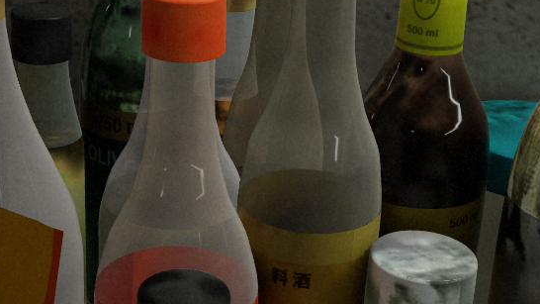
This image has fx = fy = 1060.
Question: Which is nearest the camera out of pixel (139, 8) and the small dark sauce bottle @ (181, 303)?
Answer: small dark sauce bottle @ (181, 303)

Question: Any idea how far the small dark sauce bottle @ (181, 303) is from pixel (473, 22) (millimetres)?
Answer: 296

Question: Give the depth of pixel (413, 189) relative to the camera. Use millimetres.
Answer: 473

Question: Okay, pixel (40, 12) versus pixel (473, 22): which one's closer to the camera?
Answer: pixel (40, 12)

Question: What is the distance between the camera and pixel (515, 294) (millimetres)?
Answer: 470

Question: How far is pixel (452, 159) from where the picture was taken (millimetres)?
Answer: 470

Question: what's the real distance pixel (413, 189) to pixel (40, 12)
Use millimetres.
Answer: 195

